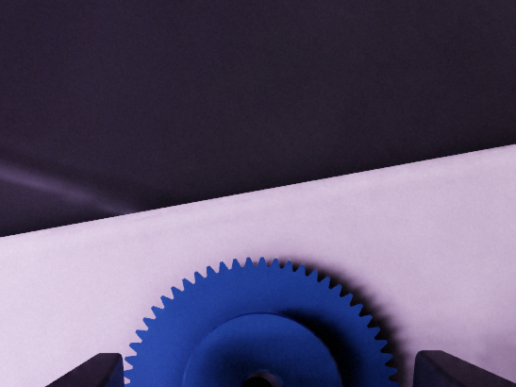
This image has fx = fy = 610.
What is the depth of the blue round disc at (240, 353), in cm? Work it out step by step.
Actual span ≈ 5.7 cm
Endpoints: (136, 353), (388, 353)
Apparent span = 388 − 136 = 252 px
Depth = focal length × actual span ÷ apparent span = 610 × 5.7 ÷ 252 = 13.8 cm
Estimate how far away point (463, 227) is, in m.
0.156
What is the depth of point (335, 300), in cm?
14.1
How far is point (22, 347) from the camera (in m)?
0.149
